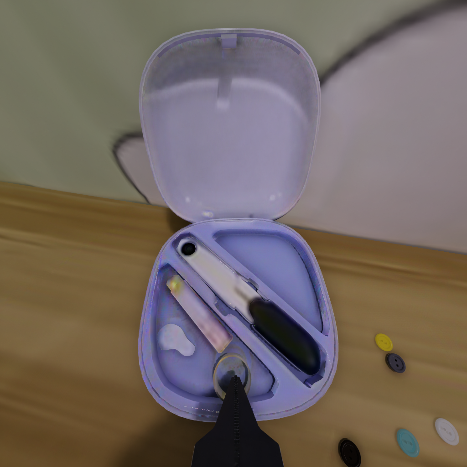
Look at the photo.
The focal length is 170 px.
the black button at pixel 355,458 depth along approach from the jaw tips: 1.1 centimeters.
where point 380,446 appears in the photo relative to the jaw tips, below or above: Below.
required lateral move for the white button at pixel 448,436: Right.
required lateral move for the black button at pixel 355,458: Right.
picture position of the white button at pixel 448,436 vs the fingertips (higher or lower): Lower.
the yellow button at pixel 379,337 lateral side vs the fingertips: Right.
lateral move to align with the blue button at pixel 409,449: 10.4 centimeters to the right.
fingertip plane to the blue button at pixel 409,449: 1.2 centimeters.
